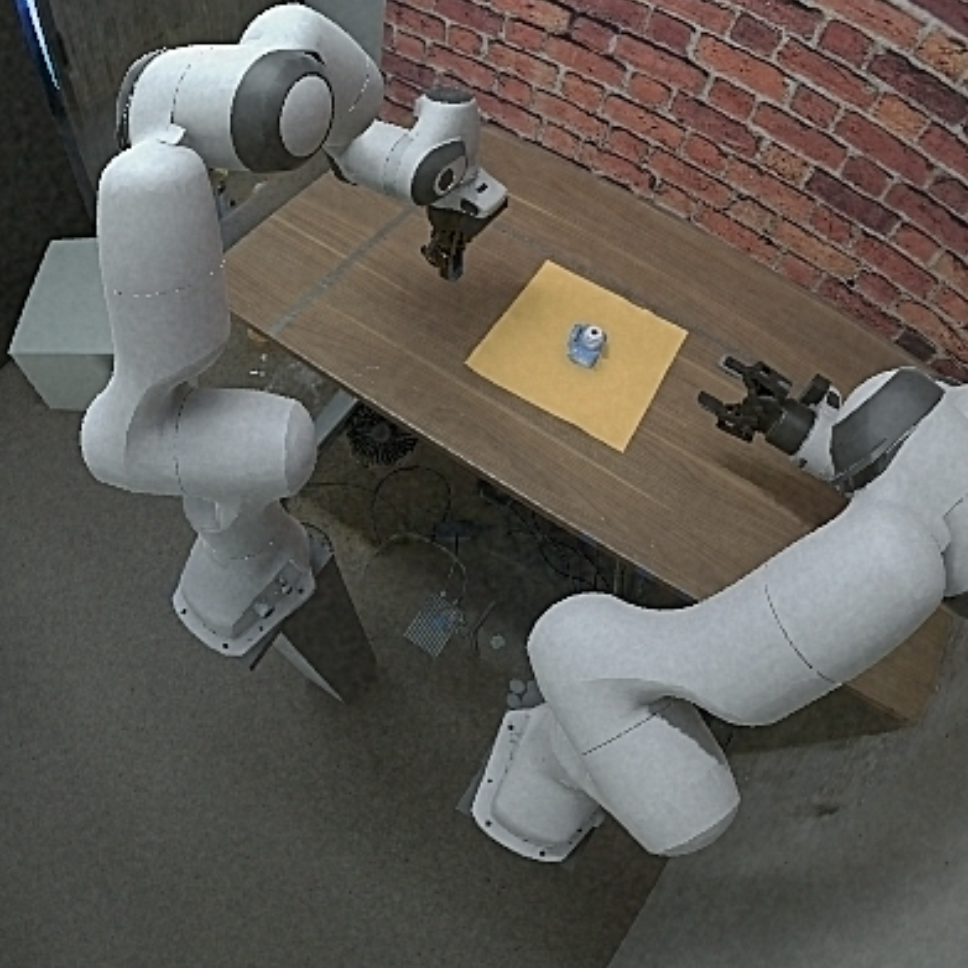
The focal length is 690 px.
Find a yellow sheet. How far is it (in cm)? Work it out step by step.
Location: (607, 392)
Endpoints: (507, 312), (655, 392)
Size in pixels = sqrt((655 - 507)^2 + (392 - 312)^2) = 168 px
Real size: about 29.8 cm
Depth = focal length * real size / size in pixels = 690 * 29.8 / 168 = 122.4 cm
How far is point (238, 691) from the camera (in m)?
1.571
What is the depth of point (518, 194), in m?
1.391
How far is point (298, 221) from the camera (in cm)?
125.5
